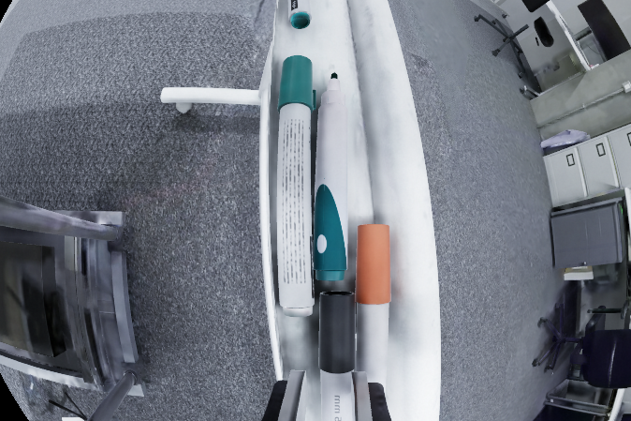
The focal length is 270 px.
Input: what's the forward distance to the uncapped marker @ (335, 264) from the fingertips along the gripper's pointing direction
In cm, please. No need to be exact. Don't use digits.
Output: two centimetres
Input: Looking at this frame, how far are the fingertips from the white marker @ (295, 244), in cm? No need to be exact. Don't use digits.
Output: seven centimetres
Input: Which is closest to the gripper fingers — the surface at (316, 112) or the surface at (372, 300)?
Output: the surface at (372, 300)
